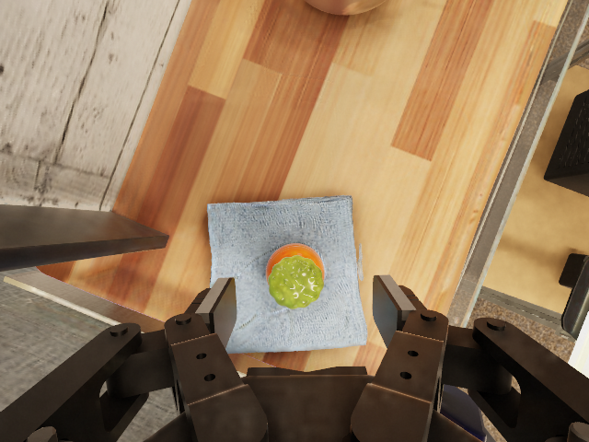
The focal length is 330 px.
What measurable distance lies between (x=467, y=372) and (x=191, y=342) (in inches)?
3.24

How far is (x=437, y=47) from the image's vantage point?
0.751ft

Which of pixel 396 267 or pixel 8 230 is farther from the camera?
pixel 396 267

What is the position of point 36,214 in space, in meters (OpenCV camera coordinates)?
(-0.122, -0.003, 0.156)

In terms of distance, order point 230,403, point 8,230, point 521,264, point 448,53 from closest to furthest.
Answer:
point 230,403, point 8,230, point 448,53, point 521,264

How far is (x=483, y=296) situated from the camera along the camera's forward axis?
0.526m

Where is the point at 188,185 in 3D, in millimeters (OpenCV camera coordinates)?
(-75, -25, 233)

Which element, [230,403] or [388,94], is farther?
[388,94]

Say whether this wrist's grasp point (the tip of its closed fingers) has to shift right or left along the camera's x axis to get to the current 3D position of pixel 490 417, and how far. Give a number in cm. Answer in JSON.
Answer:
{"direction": "right", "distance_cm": 5.2}

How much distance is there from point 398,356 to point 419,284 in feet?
0.533

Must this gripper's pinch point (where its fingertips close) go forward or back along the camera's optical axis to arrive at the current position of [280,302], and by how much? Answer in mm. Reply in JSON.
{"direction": "forward", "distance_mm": 25}

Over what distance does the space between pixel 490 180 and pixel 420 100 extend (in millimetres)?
73

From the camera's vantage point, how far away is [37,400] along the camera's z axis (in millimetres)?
75

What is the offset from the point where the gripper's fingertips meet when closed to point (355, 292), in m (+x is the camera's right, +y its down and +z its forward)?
(0.036, 0.012, 0.064)

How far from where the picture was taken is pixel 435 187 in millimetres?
229

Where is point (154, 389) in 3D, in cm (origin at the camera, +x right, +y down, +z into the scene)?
(-4.4, 5.3, 10.4)

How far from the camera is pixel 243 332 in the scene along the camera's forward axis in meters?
0.220

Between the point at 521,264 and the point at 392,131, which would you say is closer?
the point at 392,131

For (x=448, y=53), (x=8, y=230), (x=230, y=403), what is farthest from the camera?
(x=448, y=53)

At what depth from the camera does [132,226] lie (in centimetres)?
21.3

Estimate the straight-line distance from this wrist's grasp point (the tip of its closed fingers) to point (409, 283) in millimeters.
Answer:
108

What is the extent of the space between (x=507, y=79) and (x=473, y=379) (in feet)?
0.703

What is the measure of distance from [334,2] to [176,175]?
155mm

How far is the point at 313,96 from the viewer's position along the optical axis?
0.231 m

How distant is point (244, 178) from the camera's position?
0.232 m

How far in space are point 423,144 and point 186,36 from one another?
0.599 feet

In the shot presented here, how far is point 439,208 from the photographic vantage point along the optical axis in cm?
22.9
